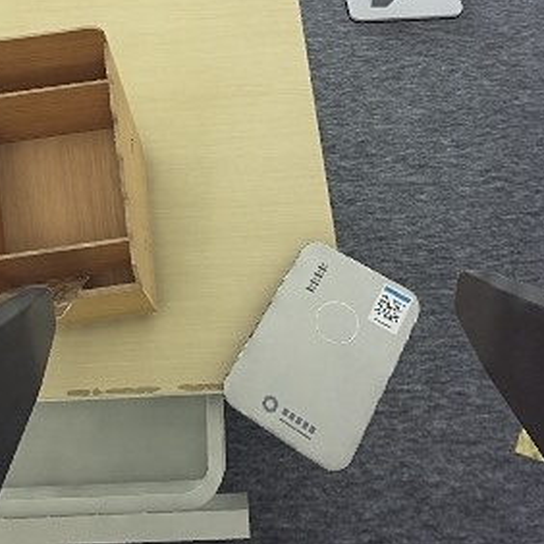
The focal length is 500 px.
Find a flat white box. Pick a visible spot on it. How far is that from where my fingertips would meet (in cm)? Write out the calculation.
Where the fingertips would meet: at (256, 303), depth ≈ 10.9 cm
Flat white box: at (350, 361), depth ≈ 31.4 cm
Ahead = object depth - fingertip depth = 31.4 - 10.9 = 20.5 cm
Right of the fingertips ≈ 7.5 cm
Down from the fingertips ≈ 7.9 cm
Total distance = sqrt(ahead^2 + right^2 + down^2) = sqrt(20.5^2 + 7.5^2 + 7.9^2) = 23.2 cm
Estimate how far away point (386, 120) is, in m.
1.26
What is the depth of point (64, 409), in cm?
45.3
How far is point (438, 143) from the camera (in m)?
1.23
